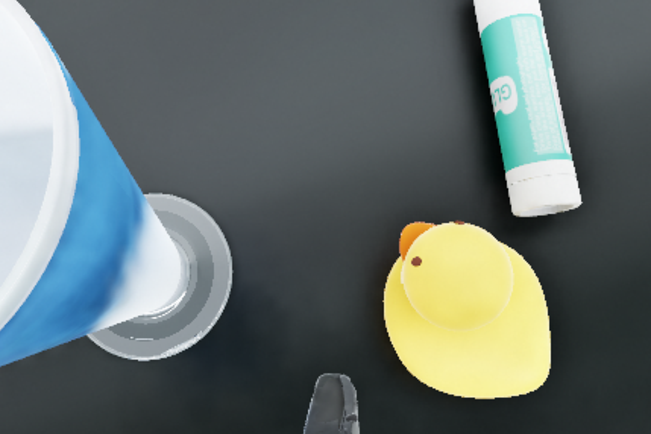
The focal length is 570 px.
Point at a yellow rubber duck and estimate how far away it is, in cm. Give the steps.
Location: (472, 339)
Edges: (384, 309), (547, 309)
Size in pixels = 547 - 384 = 163 px
True size ≈ 4.4 cm
Depth = focal length * true size / size in pixels = 570 * 4.4 / 163 = 15.4 cm
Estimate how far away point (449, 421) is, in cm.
16.7
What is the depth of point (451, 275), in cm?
13.5
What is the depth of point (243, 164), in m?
0.186
